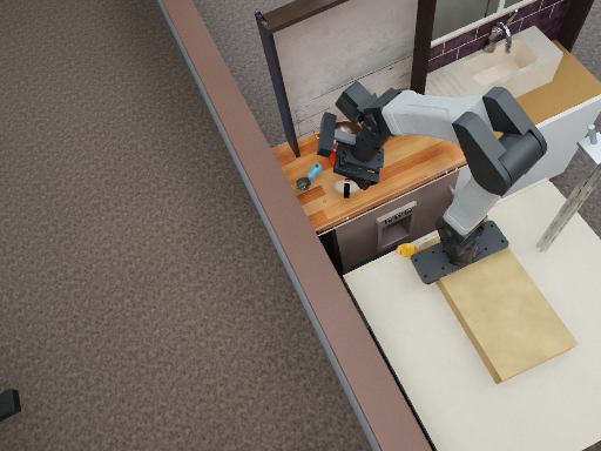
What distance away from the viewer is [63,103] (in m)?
2.13

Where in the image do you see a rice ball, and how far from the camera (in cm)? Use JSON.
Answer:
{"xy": [342, 186], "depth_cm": 117.9}

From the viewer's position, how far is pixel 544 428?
37.42 inches

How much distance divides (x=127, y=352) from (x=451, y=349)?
3.400 ft

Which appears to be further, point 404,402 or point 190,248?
point 190,248

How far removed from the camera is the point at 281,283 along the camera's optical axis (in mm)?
1636

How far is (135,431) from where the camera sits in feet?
4.88

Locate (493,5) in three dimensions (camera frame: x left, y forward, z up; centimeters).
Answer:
(-57.1, 149.2, 65.1)

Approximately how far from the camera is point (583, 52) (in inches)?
74.63

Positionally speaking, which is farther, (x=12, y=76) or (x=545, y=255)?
(x=12, y=76)

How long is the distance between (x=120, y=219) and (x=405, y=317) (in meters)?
1.18

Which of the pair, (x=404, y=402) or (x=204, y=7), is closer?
(x=404, y=402)

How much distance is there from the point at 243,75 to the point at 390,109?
1351mm

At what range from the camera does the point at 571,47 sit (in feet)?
4.55

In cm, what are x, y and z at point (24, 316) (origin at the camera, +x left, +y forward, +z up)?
(93.3, 170.4, -30.7)

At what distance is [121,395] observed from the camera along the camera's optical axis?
154.0 cm

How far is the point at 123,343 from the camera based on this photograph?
1.61 metres

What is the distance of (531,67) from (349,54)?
495 mm
